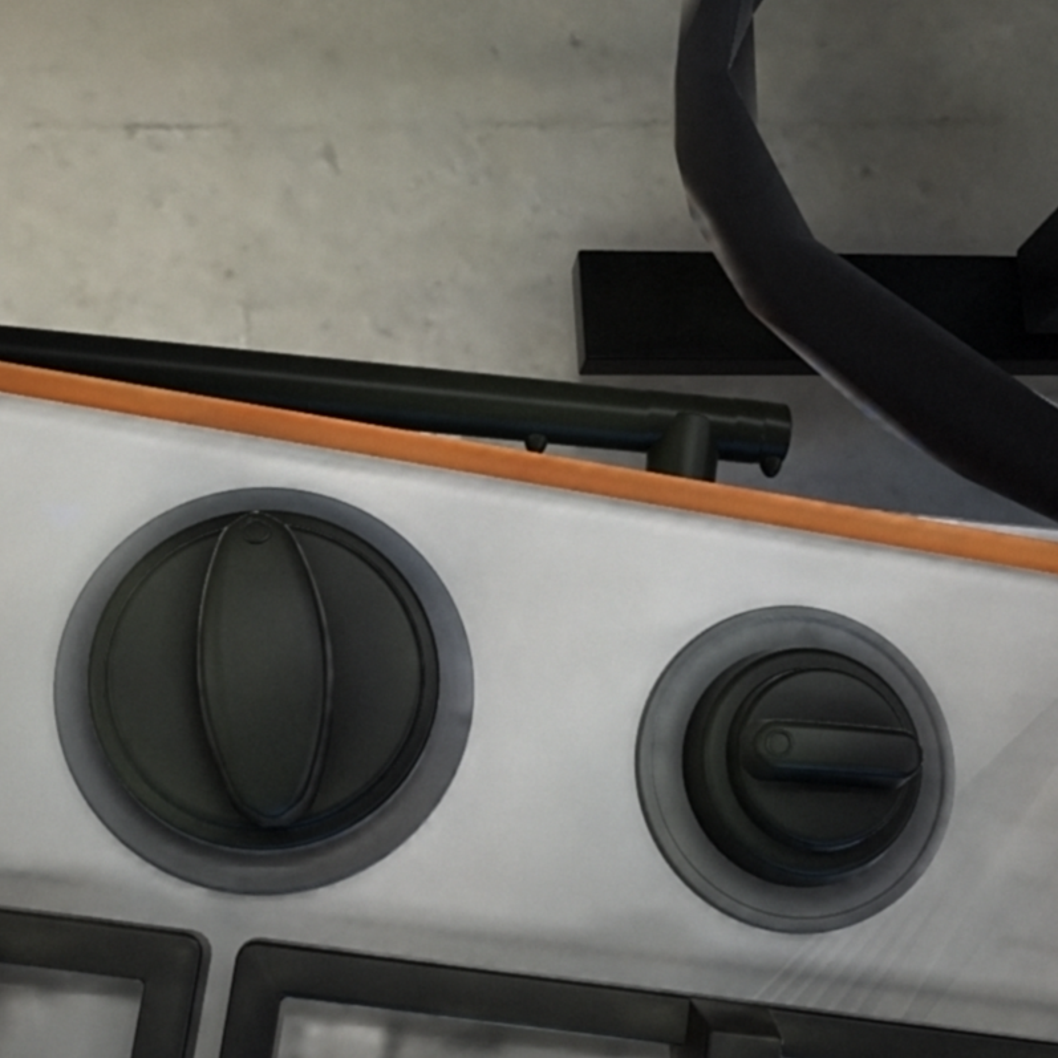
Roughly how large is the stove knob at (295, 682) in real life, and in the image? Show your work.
Actual size ≈ 4.8 cm
Opposite edges: (86, 682), (440, 682)
Size in pixels = 440 - 86 = 354 px
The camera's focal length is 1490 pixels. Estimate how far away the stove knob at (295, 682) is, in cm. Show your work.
Depth = focal length · actual size / size in pixels = 1490 · 4.8 / 354 = 20.2 cm
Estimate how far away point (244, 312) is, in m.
0.842
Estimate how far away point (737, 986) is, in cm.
22.0
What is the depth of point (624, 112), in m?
0.905
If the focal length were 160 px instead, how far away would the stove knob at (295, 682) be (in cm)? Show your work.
Depth = focal length · actual size / size in pixels = 160 · 4.8 / 354 = 2.2 cm
